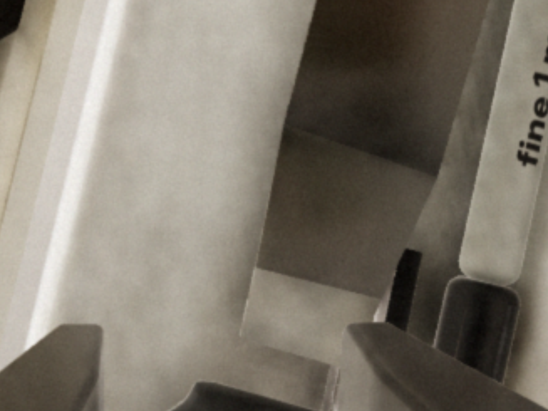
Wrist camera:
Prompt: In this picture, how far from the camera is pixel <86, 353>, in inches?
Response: Roughly 3.8 inches from the viewpoint.

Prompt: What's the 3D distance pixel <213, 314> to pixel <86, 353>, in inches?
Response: 5.1 inches

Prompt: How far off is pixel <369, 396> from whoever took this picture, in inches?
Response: Estimated at 3.9 inches.

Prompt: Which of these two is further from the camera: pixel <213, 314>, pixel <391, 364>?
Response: It's pixel <213, 314>.

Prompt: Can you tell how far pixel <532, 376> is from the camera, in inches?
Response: Its depth is about 8.4 inches.

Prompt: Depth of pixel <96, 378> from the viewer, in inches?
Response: Close to 3.6 inches.

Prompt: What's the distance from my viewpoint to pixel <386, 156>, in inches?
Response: 8.1 inches or so.

